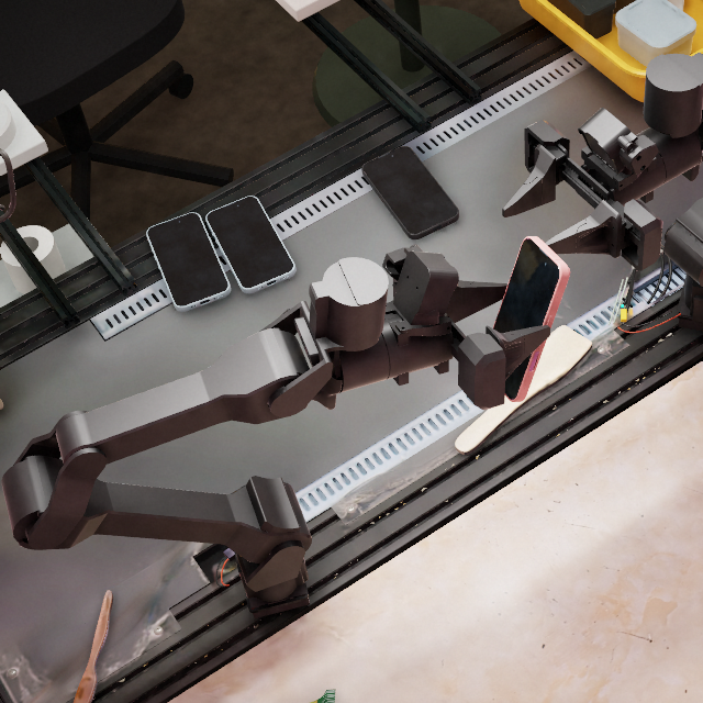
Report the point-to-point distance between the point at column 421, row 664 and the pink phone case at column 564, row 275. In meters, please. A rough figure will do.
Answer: 0.5 m
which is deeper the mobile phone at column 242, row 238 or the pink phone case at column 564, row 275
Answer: the mobile phone
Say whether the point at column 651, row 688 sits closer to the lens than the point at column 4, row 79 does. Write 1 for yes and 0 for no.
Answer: 1
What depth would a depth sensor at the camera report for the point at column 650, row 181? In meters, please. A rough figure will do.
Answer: 1.5 m
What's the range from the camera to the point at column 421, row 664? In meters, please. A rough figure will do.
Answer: 1.6 m
